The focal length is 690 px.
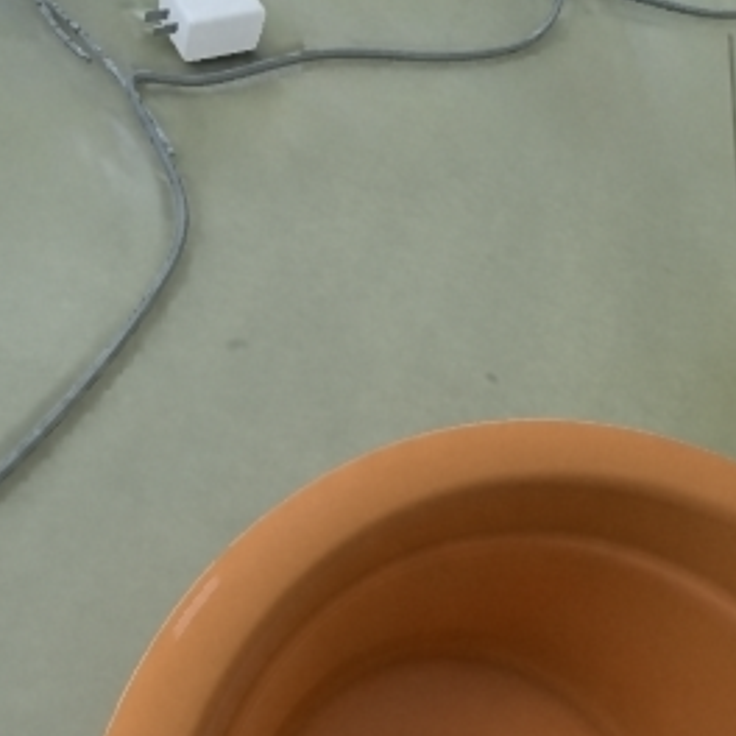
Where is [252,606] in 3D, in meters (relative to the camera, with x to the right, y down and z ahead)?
(-0.033, 0.067, 0.176)

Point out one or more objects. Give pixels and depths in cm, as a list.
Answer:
- white charger [202, 4]: 45.7 cm

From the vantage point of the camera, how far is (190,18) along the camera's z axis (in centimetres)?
44.8

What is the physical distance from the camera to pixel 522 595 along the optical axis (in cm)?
27.6

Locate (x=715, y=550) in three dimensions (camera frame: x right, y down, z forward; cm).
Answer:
(10.9, 6.6, 25.1)

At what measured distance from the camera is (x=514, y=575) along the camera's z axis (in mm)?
265

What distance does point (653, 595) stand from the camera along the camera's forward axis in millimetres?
266

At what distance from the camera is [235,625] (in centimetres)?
17.2

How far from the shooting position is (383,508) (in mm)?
203

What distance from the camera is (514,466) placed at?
22.4 cm

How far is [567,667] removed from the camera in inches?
11.93
